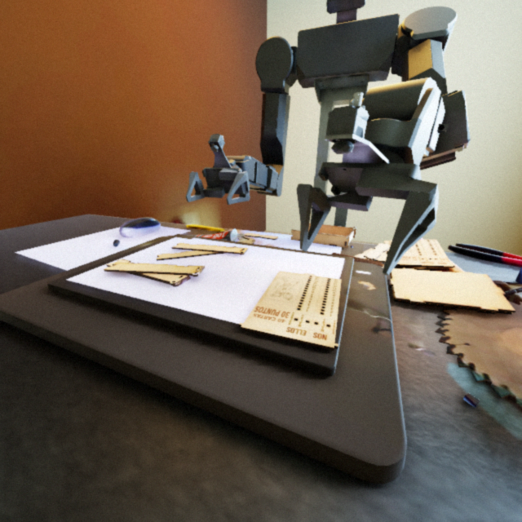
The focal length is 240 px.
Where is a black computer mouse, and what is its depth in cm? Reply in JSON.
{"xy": [138, 224], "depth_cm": 60.0}
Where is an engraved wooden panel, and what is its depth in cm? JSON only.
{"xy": [286, 313], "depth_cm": 24.2}
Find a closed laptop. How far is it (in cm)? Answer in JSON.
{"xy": [289, 353], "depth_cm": 19.9}
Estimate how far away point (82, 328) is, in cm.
24.6
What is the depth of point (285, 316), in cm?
23.8
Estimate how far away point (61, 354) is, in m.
0.239
